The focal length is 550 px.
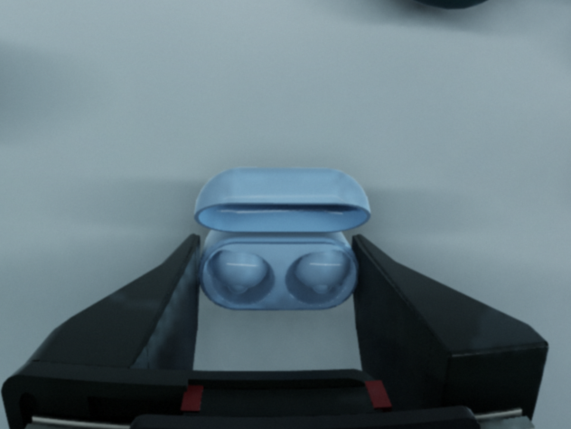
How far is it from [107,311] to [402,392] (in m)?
0.064

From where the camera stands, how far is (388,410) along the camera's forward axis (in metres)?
0.077

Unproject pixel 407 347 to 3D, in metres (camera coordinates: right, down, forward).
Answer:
(0.026, 0.028, 0.110)

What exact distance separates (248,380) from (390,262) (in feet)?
0.212

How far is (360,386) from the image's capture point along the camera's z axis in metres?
0.083

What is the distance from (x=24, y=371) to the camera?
0.079 m

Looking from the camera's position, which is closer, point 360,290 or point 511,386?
point 511,386

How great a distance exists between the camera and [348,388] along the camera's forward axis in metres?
0.082

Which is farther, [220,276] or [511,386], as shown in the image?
[220,276]

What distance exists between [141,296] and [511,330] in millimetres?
75

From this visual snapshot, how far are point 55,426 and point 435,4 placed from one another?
0.146 metres

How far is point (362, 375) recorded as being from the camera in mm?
85

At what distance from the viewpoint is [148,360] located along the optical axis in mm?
95

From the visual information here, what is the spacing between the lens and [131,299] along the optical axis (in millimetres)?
111

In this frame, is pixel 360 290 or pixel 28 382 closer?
pixel 28 382

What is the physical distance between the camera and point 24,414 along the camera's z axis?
0.266 feet

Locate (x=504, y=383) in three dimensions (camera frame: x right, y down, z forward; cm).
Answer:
(4.0, 3.1, 9.1)
